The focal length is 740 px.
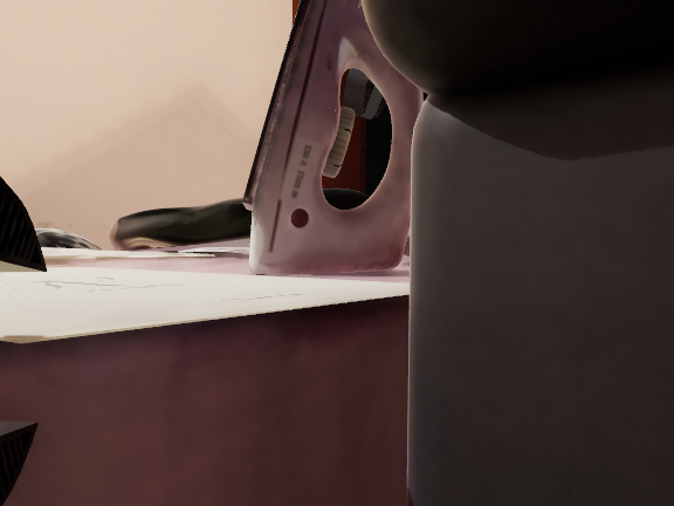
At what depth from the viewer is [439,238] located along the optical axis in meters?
0.219

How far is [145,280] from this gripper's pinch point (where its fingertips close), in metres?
0.218

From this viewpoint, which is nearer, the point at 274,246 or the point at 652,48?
the point at 652,48

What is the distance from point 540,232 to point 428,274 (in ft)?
0.124

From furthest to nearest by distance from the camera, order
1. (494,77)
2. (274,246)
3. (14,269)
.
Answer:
1. (274,246)
2. (494,77)
3. (14,269)

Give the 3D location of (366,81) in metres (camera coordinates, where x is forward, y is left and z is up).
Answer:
(0.874, -0.035, 0.203)

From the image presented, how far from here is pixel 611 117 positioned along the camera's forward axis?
187 mm

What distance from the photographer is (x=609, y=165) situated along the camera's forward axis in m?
0.187

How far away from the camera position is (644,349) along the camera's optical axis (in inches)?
7.19

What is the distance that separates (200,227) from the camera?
952 millimetres

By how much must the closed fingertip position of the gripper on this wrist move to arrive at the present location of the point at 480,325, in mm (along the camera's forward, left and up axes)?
(32, -125, 3)

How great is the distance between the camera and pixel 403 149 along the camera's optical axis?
54.5 cm

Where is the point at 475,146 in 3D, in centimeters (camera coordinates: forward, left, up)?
(21.0, -3.9, 3.0)

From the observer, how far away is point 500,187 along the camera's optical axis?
0.674ft

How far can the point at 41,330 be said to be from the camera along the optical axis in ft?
0.609

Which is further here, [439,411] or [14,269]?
[439,411]

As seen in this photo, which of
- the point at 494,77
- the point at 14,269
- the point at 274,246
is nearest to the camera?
the point at 14,269

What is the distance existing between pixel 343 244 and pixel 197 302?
0.864 ft

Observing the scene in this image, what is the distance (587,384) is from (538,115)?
0.233 ft

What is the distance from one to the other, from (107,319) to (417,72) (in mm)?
115

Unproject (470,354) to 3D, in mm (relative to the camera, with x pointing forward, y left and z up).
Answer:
(212, -38, -29)

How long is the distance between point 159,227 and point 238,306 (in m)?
0.756

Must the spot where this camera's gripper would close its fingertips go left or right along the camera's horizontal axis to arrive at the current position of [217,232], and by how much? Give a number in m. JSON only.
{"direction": "left", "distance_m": 0.067}

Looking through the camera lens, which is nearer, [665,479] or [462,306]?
[665,479]

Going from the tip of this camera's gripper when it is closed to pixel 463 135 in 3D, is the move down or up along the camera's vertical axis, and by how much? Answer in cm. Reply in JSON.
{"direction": "up", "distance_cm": 5.6}

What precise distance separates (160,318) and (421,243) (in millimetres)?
82

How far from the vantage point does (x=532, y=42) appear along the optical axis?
0.188 m
